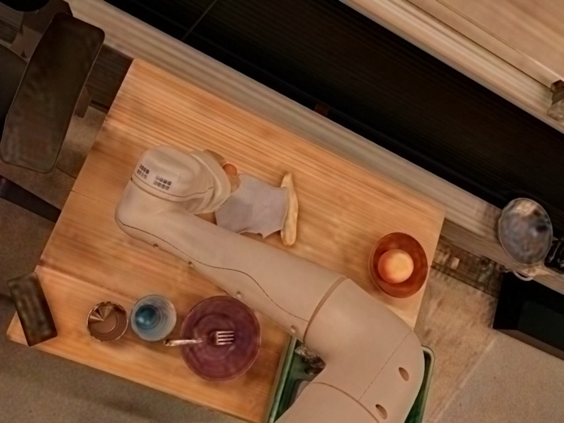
What distance separates the black eraser at pixel 43,325 from the camera, in centimeters?
The camera is 102.9 cm from the black eraser at pixel 43,325.
What's the camera's distance to the blue cup at pixel 161,322, in centimeters?
Roughly 111.8 cm.
depth of the round fruit at pixel 395,270
In centimeters, please.
Maybe 124.9 cm.
What's the distance between the black eraser at pixel 43,325 and the round fruit at pixel 395,270, in centimeters?
Looks like 70.0 cm.
How much further from the lens than pixel 163,174 is pixel 122,270, in centimeters?
About 38.9 cm.
Now determine: pixel 133,299 or pixel 254,278, which is farther from the camera?
Pixel 133,299 lies farther out.
